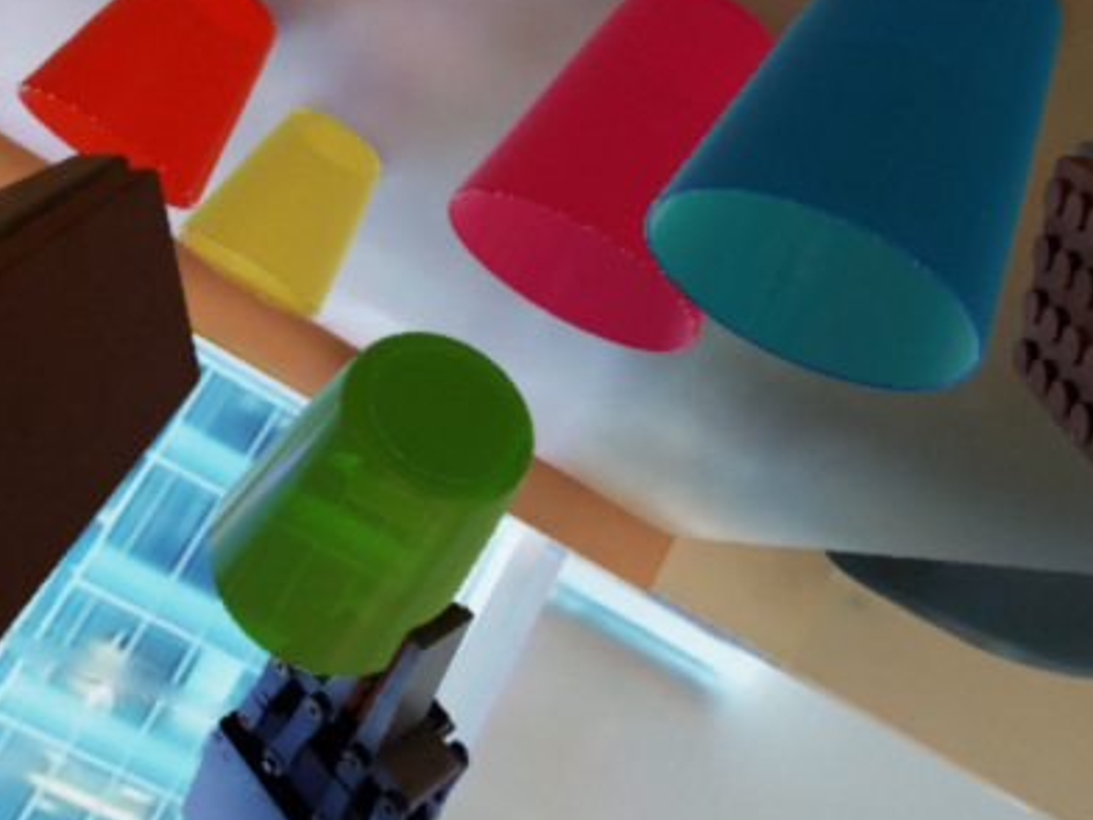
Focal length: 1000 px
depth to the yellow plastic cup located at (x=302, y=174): 477 mm
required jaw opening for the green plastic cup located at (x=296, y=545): 65 mm
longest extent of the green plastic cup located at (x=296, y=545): 104 mm
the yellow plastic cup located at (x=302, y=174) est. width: 64 mm
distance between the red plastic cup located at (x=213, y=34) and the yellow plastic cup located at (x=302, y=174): 89 mm
